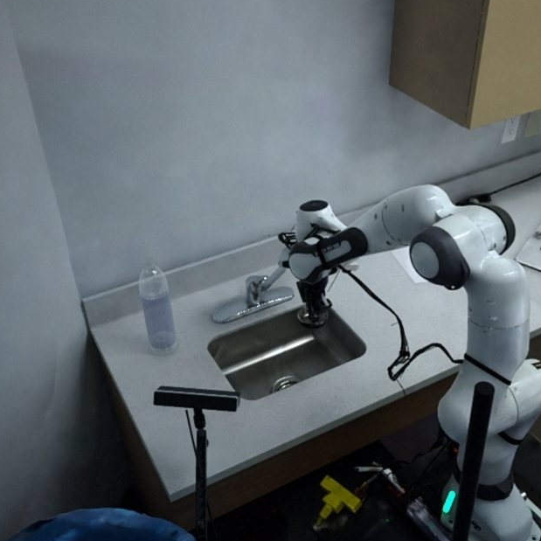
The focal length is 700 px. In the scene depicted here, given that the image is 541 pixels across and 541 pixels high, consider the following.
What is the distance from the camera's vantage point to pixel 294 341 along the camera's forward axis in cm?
208.5

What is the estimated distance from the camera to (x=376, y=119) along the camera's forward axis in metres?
2.059

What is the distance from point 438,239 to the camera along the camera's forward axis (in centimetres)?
120.9

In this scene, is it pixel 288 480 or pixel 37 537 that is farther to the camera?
pixel 288 480

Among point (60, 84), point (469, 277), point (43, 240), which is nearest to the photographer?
point (469, 277)

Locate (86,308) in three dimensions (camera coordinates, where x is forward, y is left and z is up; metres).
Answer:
(1.912, 0.503, -0.105)

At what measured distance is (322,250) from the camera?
1489 millimetres

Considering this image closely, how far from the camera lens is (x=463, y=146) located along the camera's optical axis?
2298 millimetres

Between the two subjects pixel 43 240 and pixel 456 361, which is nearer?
pixel 456 361

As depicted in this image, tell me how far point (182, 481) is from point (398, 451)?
3.691 feet

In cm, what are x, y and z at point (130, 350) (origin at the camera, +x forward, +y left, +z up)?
(187.9, 37.6, -21.6)

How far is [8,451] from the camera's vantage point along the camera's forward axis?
1681mm

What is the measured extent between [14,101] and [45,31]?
6.40 inches

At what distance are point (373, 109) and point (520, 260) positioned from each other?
0.647 m

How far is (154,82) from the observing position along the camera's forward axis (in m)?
1.675

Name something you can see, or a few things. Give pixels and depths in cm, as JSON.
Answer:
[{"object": "clear water bottle", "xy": [157, 308], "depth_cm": 176.4}, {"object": "faucet base plate", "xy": [233, 313], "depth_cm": 196.5}]

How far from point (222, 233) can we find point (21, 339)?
0.632m

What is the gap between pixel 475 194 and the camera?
2.436m
